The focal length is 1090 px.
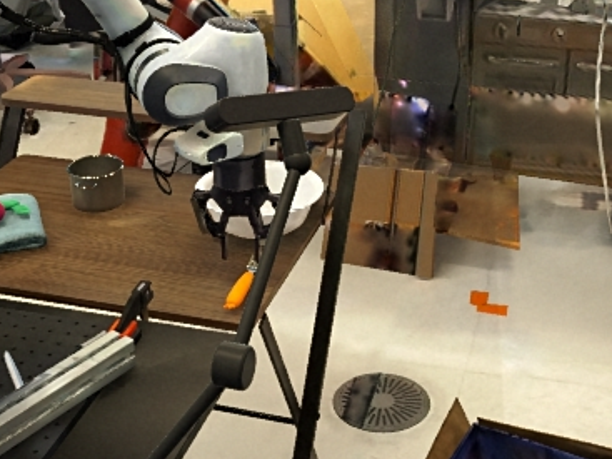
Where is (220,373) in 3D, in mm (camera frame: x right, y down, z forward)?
(-80, 135, 1038)

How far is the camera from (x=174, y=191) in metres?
1.933

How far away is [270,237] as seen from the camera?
1.103 m

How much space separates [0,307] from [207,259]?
1.108 ft

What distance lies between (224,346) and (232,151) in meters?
0.475

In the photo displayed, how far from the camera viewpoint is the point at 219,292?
1.623m

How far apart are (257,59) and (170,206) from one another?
0.512m

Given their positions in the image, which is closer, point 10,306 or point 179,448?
point 179,448

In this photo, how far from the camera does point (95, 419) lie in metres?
1.310

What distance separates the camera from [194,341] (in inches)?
57.30

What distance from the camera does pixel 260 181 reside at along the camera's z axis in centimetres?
152.5

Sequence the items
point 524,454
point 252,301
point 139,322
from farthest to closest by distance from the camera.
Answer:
point 524,454, point 139,322, point 252,301

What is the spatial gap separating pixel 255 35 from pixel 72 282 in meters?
0.497

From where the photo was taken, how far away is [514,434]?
200.4 centimetres

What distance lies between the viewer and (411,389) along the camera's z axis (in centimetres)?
251.4

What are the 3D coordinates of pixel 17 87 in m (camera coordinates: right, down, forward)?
(-0.537, -0.264, 2.037)

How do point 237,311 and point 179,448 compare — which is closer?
point 179,448
